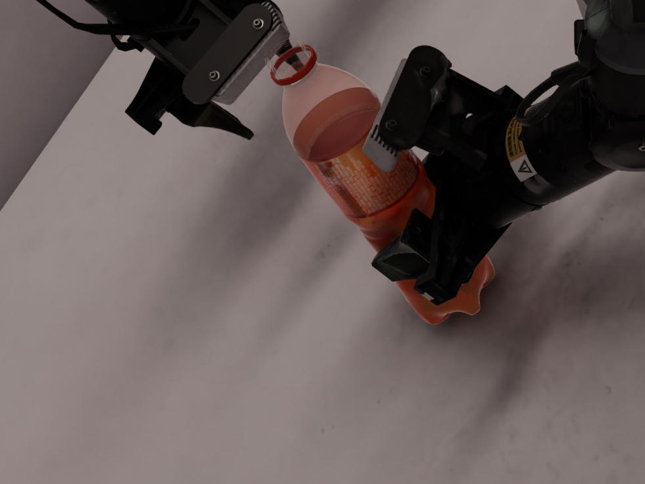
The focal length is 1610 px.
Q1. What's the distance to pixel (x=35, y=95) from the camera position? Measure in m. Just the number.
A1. 1.47

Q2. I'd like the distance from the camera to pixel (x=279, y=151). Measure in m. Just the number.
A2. 1.28

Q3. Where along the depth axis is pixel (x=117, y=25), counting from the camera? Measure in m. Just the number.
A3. 1.07

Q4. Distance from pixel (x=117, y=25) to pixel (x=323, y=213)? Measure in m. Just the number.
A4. 0.25

